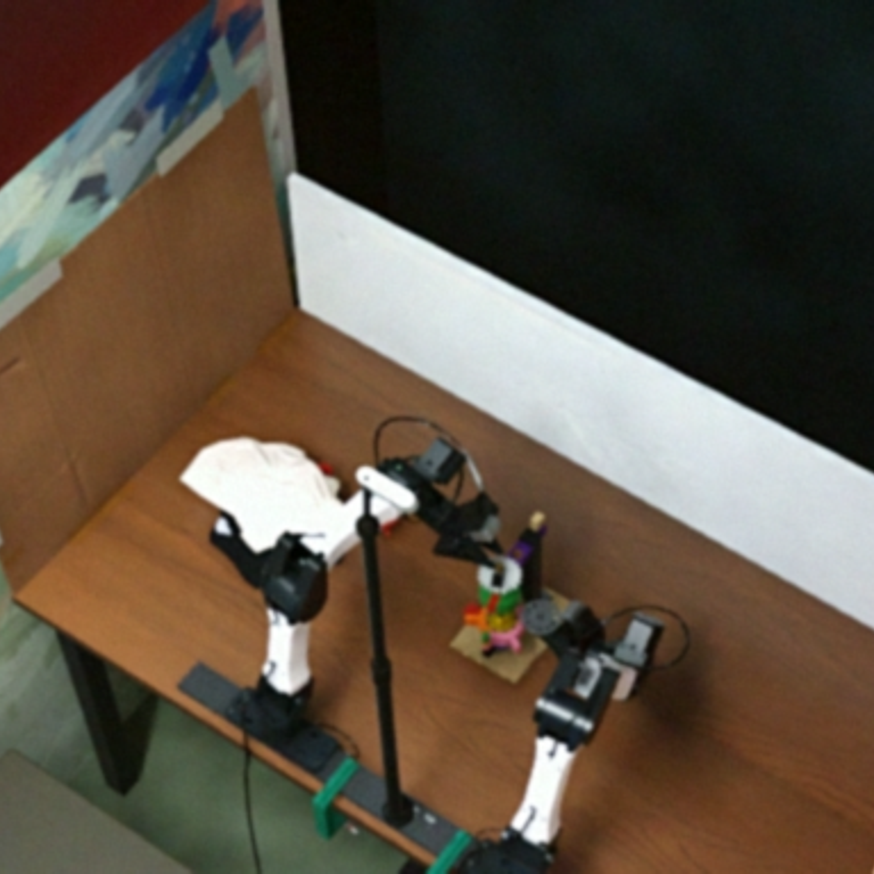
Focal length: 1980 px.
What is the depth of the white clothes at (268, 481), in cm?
382.9
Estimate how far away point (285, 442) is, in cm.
380.1
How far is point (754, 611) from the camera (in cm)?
356.3
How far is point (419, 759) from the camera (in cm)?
338.5
